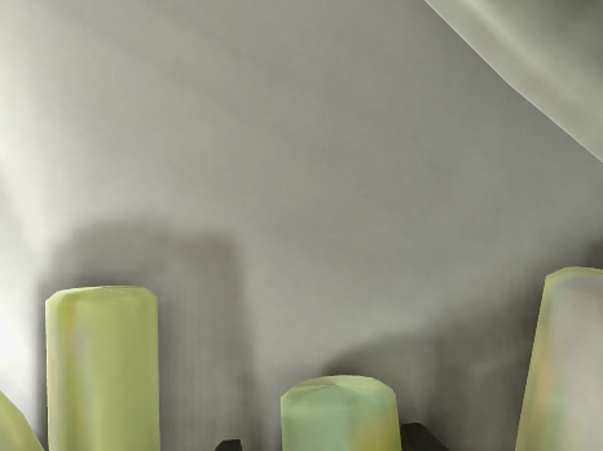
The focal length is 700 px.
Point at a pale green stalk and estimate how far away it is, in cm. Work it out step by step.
Location: (87, 402)
Endpoints: (46, 369), (159, 367)
Size in pixels = sqrt((159 - 46)**2 + (369 - 367)**2) = 113 px
Physical size ~ 1.6 cm
Distance from the camera = focal length * physical size / size in pixels = 700 * 1.6 / 113 = 9.9 cm
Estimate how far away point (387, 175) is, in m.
0.107
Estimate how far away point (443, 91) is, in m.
0.104
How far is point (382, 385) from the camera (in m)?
0.101
